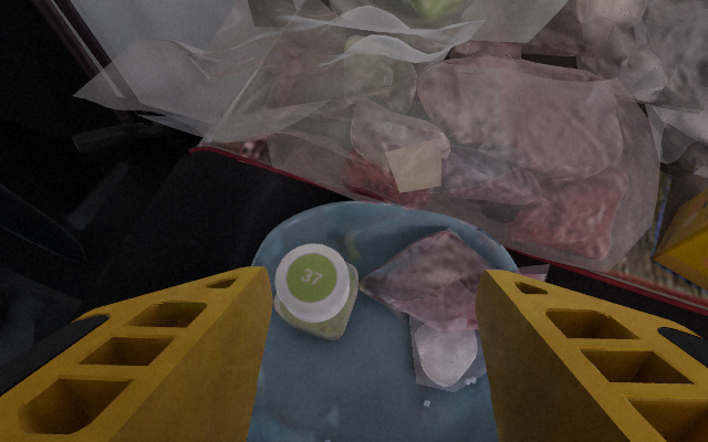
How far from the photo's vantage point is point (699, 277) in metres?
0.205

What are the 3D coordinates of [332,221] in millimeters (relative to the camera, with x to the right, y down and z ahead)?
(-12, 0, 209)

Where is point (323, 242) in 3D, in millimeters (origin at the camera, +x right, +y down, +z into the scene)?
(-17, 12, 214)

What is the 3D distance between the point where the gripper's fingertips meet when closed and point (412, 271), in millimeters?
88

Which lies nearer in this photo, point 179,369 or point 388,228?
point 179,369

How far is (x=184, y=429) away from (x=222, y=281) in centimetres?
3.3

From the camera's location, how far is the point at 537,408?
0.214 feet

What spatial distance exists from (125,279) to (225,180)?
8.0 centimetres

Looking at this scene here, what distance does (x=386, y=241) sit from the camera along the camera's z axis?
214 mm

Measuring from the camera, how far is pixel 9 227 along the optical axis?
2.183 ft

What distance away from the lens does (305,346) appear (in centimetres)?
19.6

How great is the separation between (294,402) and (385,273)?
0.075m

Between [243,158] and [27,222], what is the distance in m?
0.691

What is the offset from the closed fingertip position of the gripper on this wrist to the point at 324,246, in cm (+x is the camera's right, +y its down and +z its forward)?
(-1.6, -0.5, 6.1)

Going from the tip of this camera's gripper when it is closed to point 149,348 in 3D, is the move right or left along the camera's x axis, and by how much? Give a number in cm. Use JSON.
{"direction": "left", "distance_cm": 3.9}

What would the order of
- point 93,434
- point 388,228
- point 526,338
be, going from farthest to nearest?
point 388,228 → point 526,338 → point 93,434

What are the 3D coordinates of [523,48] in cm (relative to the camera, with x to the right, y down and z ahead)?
(10.0, -10.1, 22.9)

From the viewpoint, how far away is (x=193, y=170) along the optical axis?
251 millimetres

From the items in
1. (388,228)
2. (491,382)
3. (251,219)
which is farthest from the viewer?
(251,219)

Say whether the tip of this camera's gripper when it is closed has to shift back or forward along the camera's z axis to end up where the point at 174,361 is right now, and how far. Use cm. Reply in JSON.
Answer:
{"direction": "back", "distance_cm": 4.1}

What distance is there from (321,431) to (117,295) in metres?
0.132

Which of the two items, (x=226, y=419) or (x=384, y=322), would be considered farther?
(x=384, y=322)

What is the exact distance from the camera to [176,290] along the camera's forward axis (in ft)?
0.267

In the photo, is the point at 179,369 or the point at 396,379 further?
the point at 396,379

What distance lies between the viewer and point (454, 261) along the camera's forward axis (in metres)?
0.186

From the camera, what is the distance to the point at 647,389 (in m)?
0.051

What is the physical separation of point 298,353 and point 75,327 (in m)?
0.138
